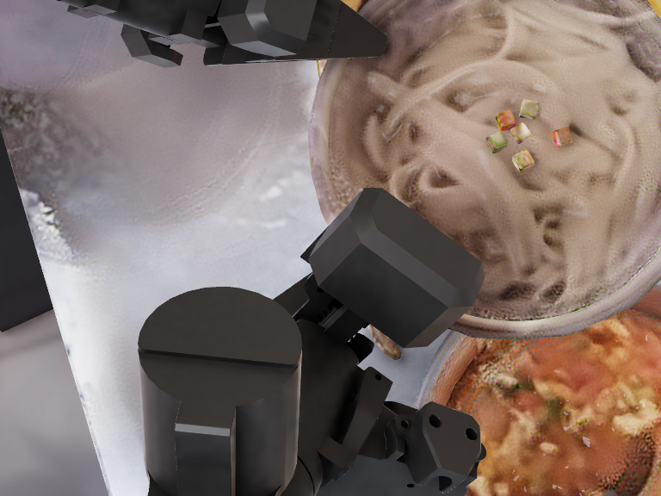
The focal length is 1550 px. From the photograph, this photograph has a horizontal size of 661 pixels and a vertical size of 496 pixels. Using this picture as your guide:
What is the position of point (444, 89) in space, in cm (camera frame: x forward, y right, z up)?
(75.0, 5.5, 7.7)

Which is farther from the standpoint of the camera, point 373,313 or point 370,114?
point 370,114

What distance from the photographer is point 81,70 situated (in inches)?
39.68

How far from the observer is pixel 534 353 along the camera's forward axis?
0.930 meters

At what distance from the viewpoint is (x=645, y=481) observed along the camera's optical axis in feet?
3.012

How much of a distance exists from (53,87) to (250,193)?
148 millimetres

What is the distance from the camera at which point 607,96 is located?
750mm

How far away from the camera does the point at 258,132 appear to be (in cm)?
99.5

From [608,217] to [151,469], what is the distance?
0.934ft

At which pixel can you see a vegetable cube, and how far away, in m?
(521, 158), 0.727 m

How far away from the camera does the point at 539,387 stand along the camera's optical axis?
92.6cm

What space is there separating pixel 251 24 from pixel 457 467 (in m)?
0.201

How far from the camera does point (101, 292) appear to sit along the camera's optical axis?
0.974 m

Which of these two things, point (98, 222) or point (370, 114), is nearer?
point (370, 114)

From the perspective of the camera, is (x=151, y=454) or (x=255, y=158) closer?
(x=151, y=454)

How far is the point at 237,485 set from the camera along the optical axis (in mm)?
545

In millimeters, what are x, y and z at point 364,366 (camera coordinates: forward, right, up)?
(959, 21, -73)

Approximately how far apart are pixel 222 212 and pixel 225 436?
1.585ft
